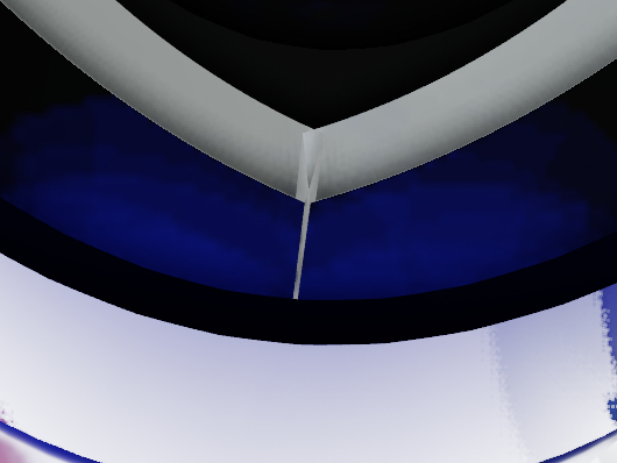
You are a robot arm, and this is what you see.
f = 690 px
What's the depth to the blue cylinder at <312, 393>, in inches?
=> 0.8
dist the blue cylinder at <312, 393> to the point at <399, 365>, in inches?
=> 0.1
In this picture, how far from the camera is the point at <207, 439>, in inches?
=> 0.9
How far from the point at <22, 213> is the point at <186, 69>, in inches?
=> 0.2
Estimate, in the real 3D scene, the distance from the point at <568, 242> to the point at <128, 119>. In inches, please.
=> 0.6
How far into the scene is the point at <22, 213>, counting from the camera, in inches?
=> 0.7
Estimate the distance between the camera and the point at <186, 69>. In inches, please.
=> 0.7
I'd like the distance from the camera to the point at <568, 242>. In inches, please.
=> 0.9
